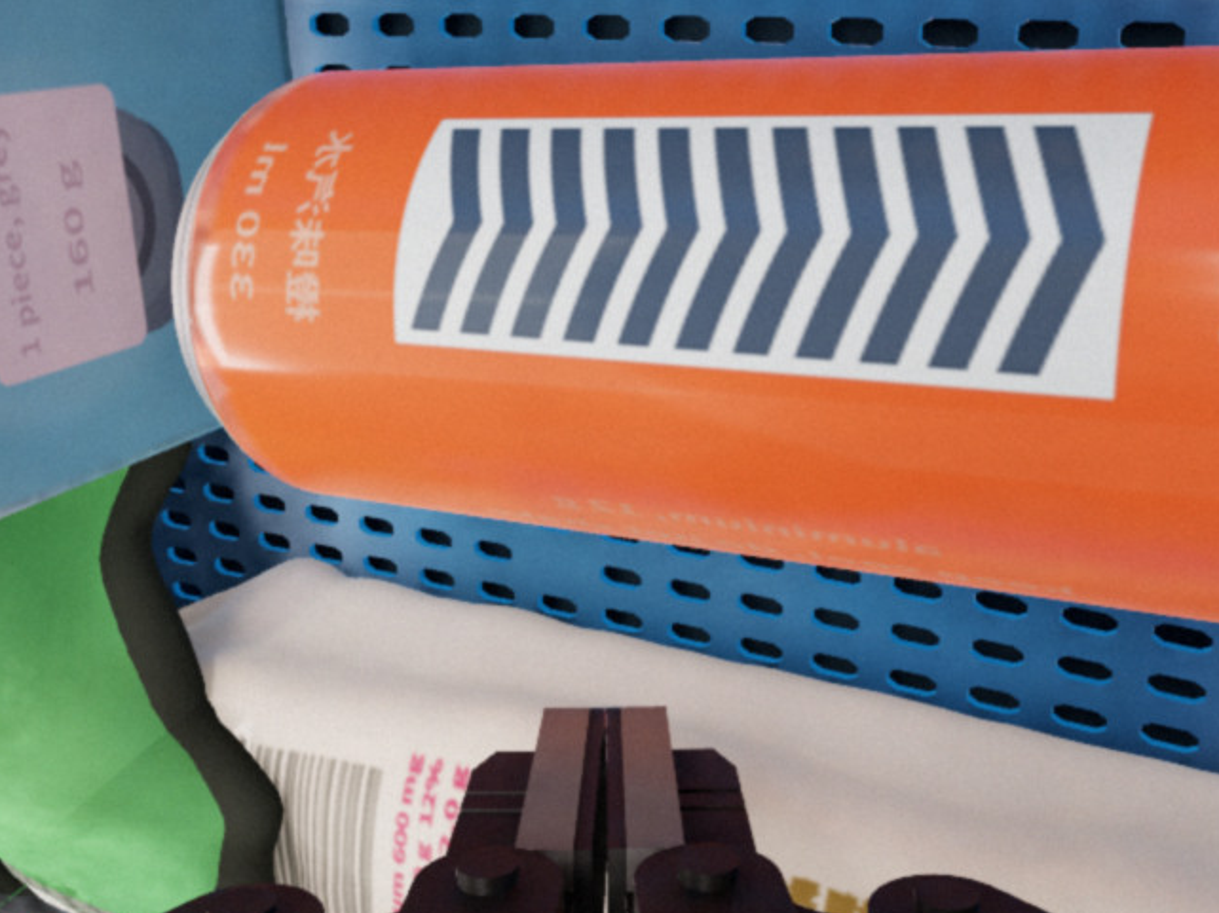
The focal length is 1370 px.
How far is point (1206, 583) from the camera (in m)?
0.124
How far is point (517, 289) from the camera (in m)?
0.142
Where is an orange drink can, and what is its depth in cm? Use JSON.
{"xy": [504, 295], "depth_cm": 14.3}
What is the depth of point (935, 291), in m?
0.123
